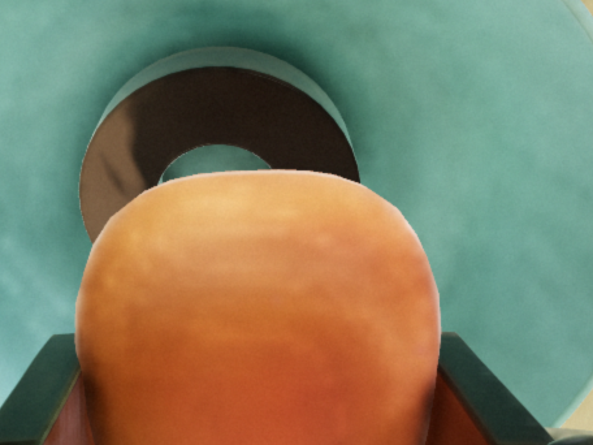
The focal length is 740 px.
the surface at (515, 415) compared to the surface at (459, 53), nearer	The surface at (515, 415).
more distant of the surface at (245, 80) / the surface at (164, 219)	The surface at (245, 80).
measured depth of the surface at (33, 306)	0.21 m.
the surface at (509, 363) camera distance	0.19 m.
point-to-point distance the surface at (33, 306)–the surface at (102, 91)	0.07 m.
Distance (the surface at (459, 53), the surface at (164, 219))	0.12 m.
